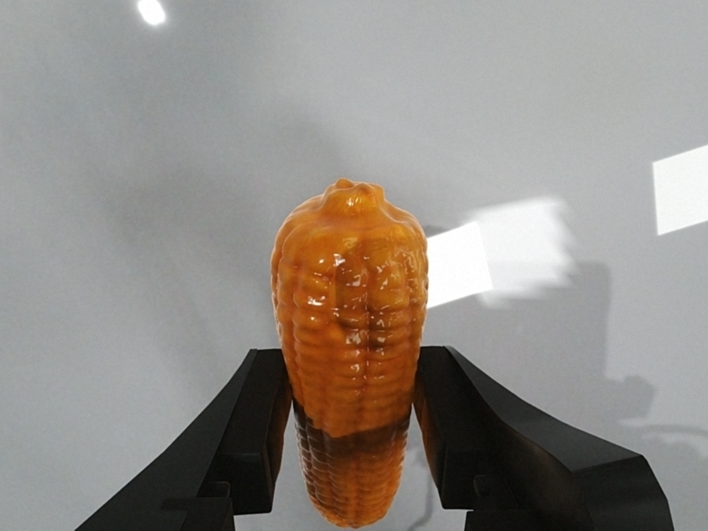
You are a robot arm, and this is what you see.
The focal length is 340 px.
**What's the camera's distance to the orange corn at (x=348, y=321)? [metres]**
0.076

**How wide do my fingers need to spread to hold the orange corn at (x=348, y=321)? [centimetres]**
3.5

